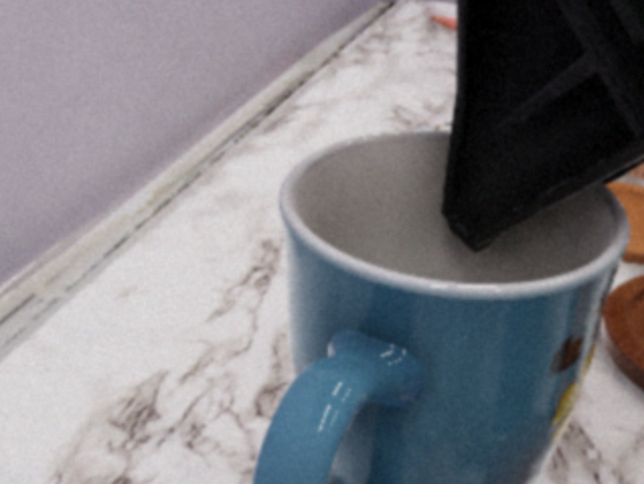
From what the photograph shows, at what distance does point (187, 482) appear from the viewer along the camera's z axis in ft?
1.113

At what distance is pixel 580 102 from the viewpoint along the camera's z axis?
0.680ft

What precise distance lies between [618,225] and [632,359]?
0.214 metres

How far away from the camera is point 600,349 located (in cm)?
42.0

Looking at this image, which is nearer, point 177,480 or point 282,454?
point 282,454

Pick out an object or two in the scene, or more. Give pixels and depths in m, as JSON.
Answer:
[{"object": "large blue cup", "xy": [389, 343], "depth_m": 0.187}]

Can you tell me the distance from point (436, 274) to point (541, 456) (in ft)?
0.216

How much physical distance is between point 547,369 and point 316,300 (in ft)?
0.174

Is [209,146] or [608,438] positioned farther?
[209,146]

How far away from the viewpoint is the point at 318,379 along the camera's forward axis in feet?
0.553

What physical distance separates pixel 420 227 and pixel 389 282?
0.079 metres

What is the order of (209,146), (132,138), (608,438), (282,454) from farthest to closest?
1. (209,146)
2. (132,138)
3. (608,438)
4. (282,454)

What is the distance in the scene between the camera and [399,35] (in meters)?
0.837

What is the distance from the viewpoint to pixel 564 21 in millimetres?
204

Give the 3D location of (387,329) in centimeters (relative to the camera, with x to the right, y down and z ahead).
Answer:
(1.4, 1.8, 18.5)

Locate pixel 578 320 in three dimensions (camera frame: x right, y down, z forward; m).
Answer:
(0.056, 0.017, 0.189)

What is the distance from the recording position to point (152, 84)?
0.567 meters

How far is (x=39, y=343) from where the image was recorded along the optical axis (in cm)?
41.0
